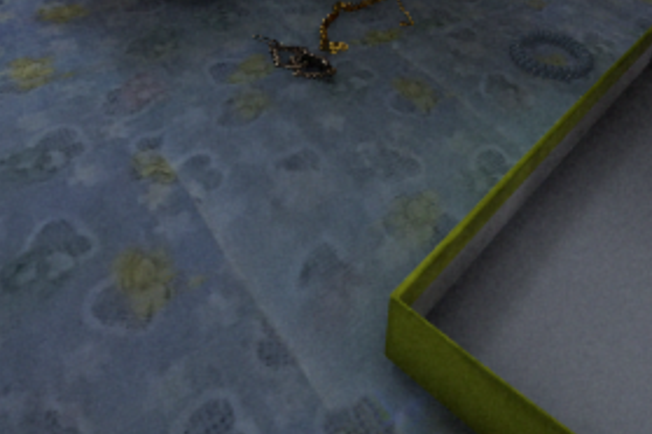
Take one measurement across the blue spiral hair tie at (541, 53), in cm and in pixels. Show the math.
True size ≈ 5.2 cm
Endpoints: (507, 48), (593, 62)
Size in pixels = √((593 − 507)² + (62 − 48)²) = 87 px
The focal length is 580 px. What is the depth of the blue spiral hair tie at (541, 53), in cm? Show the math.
Distance from the camera = focal length × true size / size in pixels = 580 × 5.2 / 87 = 34.7 cm
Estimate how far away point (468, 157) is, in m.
0.294
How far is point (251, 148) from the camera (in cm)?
28.5
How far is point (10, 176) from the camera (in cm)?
25.7
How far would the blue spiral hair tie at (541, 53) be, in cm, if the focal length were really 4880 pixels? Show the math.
Distance from the camera = focal length × true size / size in pixels = 4880 × 5.2 / 87 = 291.7 cm
